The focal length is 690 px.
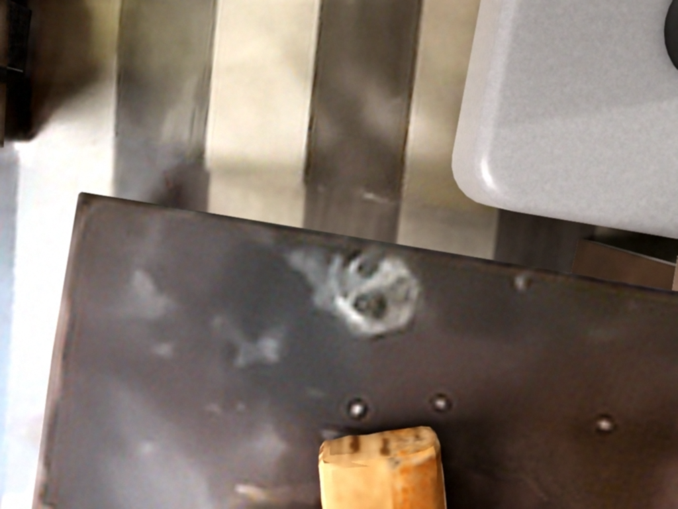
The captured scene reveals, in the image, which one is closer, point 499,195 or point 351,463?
point 351,463

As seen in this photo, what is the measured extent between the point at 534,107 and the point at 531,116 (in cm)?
1.1

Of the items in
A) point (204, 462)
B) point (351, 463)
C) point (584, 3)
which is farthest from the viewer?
point (584, 3)

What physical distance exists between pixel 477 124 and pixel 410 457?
62.9 cm

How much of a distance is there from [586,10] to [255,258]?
66.3cm

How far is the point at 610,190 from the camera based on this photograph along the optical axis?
0.764m

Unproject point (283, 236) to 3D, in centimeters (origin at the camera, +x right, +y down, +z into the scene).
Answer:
(-1.7, -0.5, 21.0)

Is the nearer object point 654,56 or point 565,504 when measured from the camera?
point 565,504

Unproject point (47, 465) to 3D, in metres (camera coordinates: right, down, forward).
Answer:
(-0.093, 0.068, 0.221)

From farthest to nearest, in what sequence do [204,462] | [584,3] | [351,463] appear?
[584,3] → [204,462] → [351,463]

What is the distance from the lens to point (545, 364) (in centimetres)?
21.2

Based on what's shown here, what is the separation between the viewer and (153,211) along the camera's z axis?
0.210 m

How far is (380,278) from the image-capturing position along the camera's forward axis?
0.210 m

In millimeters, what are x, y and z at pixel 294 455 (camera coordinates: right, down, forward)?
(-14, 63, 218)

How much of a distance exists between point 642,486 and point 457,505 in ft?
0.189

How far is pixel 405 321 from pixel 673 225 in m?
0.660

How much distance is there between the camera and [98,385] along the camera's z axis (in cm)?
21.7

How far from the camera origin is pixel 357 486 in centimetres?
19.8

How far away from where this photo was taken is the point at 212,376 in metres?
0.216

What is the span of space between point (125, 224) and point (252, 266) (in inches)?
1.62

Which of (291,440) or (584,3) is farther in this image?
(584,3)

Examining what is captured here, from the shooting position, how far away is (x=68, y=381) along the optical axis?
0.217 metres

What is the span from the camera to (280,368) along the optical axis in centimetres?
21.5
